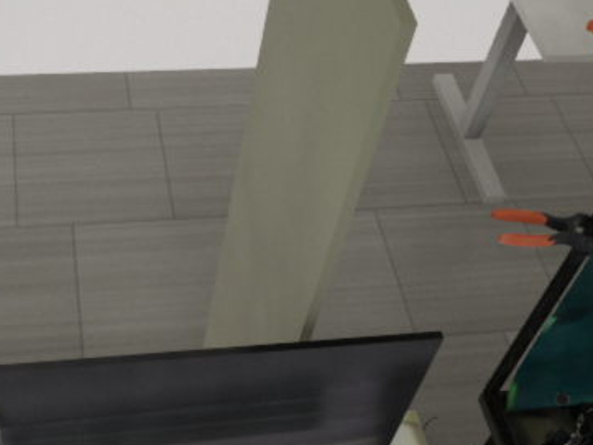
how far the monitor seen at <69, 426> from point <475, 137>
2.29 m
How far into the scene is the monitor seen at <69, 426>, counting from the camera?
1.68 m
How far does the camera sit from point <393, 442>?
2.05 m
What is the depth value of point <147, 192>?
3.27 m
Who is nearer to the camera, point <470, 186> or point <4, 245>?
Point <4, 245>
